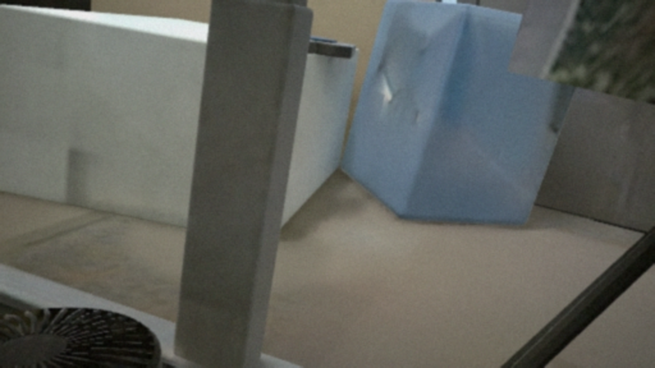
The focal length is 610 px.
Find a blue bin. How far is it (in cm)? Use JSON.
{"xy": [421, 115], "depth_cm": 124.6}
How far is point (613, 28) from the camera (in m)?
0.430
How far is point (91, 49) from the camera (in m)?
0.984
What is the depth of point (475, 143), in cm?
126.8
